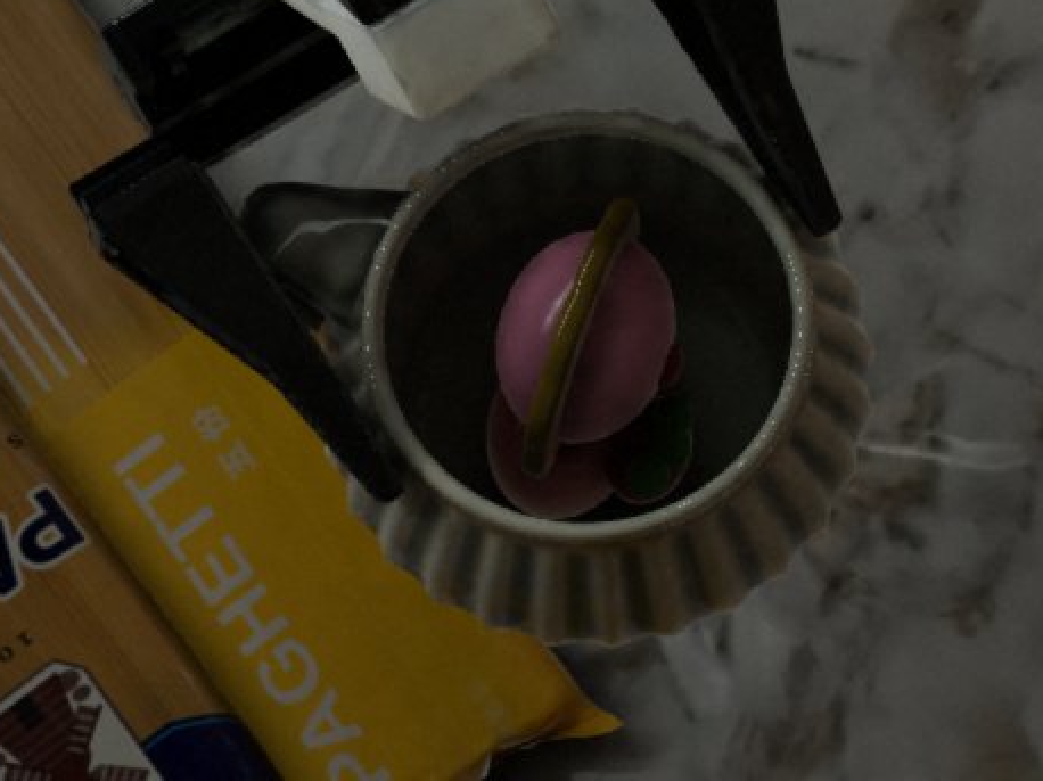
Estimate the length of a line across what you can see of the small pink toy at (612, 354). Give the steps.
Real size ≈ 3.5 cm
Opposite edges: (499, 375), (678, 342)
Apparent size = sqrt((678 - 499)^2 + (375 - 342)^2) = 182 px
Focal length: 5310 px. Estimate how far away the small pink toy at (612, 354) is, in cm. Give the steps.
Distance from the camera = focal length * real size / apparent size = 5310 * 3.5 / 182 = 102.1 cm
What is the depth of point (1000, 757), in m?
1.323
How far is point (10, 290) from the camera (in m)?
1.318
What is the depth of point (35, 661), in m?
1.292
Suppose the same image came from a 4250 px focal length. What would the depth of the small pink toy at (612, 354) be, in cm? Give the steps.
Distance from the camera = focal length * real size / apparent size = 4250 * 3.5 / 182 = 81.7 cm
